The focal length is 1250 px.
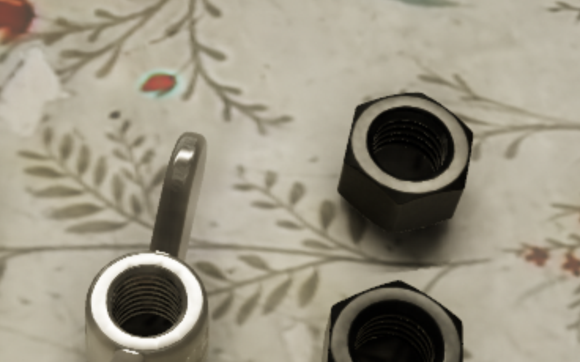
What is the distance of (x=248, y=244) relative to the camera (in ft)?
0.69

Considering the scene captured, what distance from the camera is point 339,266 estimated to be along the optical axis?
0.21m

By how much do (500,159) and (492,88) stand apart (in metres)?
0.02

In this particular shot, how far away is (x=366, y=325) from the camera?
19.5 centimetres

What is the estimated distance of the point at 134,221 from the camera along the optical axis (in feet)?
0.70

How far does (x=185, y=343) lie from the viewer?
0.18m

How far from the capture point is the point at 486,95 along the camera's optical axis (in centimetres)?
23.4

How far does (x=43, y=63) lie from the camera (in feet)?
0.75

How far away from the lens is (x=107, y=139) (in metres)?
0.22

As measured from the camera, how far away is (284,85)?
0.756 ft

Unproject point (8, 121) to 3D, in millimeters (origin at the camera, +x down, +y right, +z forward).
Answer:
(-10, -49, 221)

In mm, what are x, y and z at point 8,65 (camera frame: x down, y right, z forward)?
(-21, -50, 227)

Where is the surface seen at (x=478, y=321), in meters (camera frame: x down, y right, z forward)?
(0.024, 0.032, 0.208)
